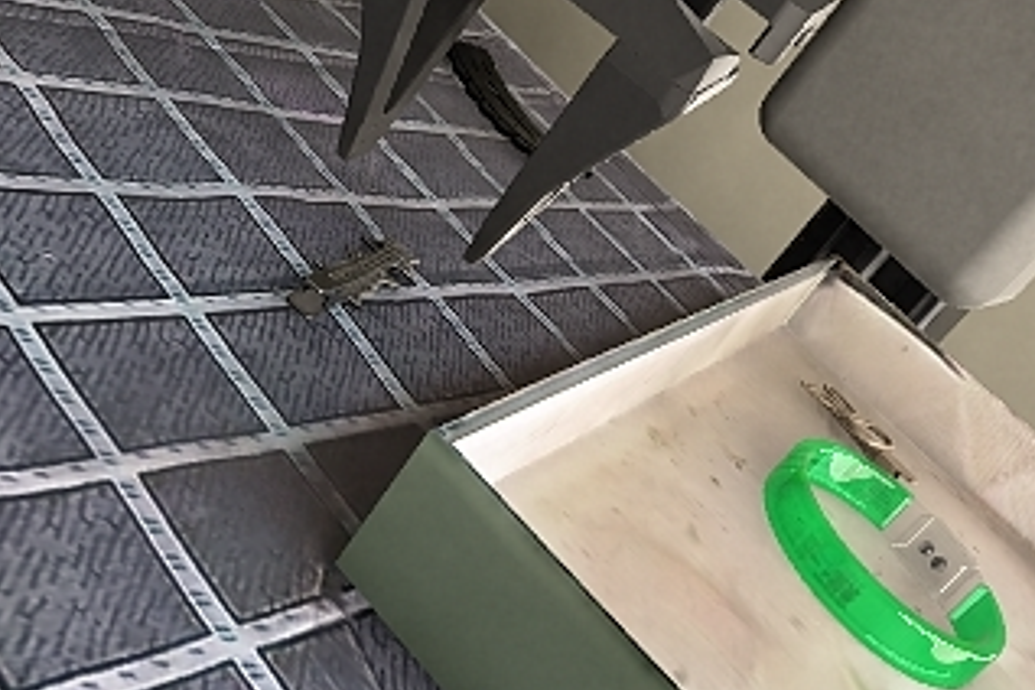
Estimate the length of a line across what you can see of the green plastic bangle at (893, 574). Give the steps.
Actual span ≈ 7.5 cm
Opposite edges: (781, 462), (985, 666)
Span in pixels = √((985 − 781)² + (666 − 462)²) = 288 px
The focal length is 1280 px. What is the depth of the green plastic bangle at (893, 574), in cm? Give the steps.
Distance = focal length × actual span / span in pixels = 1280 × 7.5 / 288 = 33.3 cm
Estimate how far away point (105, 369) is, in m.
0.252
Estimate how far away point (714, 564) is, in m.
0.322
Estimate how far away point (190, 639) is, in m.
0.212
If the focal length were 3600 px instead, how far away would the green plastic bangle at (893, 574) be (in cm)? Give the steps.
Distance = focal length × actual span / span in pixels = 3600 × 7.5 / 288 = 93.8 cm
